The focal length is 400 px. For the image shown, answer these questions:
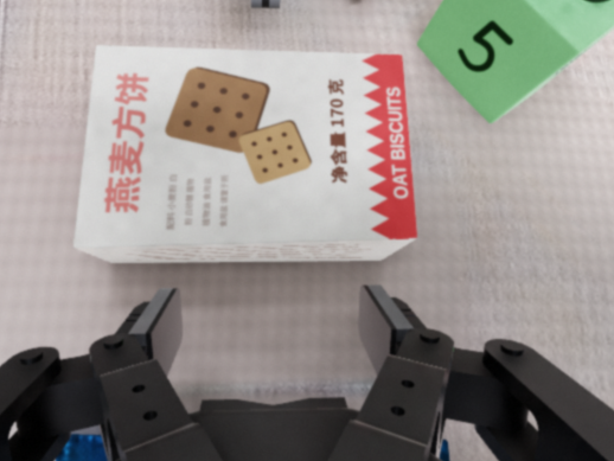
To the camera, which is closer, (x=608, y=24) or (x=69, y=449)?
(x=69, y=449)

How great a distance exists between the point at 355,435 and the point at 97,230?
0.14m

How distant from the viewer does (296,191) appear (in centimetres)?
17.6

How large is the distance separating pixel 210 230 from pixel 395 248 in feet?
0.29

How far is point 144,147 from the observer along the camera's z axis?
0.561 ft

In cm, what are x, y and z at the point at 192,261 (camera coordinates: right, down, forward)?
(-6.1, 1.6, 20.5)

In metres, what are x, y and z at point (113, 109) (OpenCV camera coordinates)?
(-0.089, -0.055, 0.173)

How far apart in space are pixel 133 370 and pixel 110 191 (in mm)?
106

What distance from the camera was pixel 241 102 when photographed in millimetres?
182

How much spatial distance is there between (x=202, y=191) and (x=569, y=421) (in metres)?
0.14

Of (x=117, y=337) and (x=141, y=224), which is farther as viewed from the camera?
(x=141, y=224)

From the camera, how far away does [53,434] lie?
94 mm

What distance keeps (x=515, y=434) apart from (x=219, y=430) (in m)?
0.07

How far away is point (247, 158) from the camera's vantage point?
176 millimetres

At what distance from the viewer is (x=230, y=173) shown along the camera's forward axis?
0.17m

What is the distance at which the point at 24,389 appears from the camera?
82 mm

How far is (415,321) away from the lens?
130 mm

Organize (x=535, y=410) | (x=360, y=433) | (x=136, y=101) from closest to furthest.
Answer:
(x=360, y=433)
(x=535, y=410)
(x=136, y=101)

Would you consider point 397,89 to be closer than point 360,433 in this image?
No

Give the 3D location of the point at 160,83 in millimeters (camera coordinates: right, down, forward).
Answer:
(-69, -69, 179)

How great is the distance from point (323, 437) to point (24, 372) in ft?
0.23

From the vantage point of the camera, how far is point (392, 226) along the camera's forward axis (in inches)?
7.04

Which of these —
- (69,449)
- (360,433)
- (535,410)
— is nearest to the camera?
(360,433)
